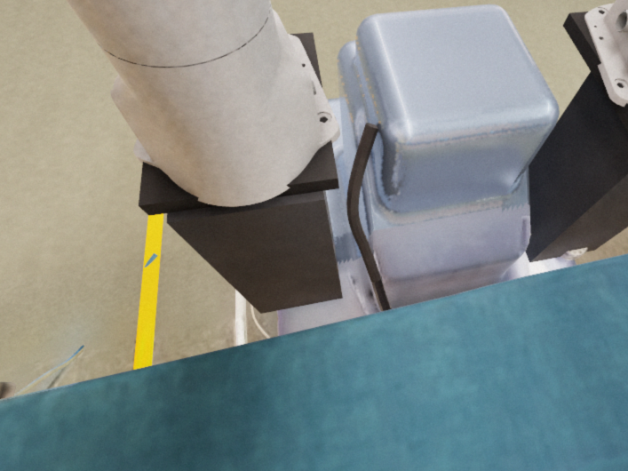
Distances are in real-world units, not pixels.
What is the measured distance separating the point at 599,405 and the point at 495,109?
287 millimetres

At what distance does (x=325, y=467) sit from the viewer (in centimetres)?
27.9

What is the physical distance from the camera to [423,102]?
378mm

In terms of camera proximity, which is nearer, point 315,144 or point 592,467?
point 592,467

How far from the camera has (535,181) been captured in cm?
59.5

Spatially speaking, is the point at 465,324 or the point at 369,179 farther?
the point at 369,179

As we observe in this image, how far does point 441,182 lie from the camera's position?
45.1cm

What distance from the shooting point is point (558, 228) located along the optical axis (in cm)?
54.9

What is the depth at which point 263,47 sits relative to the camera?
258mm

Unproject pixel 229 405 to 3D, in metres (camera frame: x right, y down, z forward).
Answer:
(-0.055, 0.121, 0.305)

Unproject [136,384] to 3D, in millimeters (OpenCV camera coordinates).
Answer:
(-121, 106, 321)

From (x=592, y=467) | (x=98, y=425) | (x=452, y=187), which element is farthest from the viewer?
(x=452, y=187)

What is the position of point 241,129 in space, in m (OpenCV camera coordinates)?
(-0.049, -0.079, 0.293)

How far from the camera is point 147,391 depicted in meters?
0.318

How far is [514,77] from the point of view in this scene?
0.380m

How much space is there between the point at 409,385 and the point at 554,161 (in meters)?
0.448

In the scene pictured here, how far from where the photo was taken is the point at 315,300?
0.677 metres

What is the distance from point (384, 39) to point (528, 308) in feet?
1.089

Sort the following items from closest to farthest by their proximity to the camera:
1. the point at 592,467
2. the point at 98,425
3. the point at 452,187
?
the point at 592,467, the point at 98,425, the point at 452,187

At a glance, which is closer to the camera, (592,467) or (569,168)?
(592,467)

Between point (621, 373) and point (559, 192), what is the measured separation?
0.347m

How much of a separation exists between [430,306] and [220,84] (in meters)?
0.227

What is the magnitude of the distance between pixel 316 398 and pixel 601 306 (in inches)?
9.81
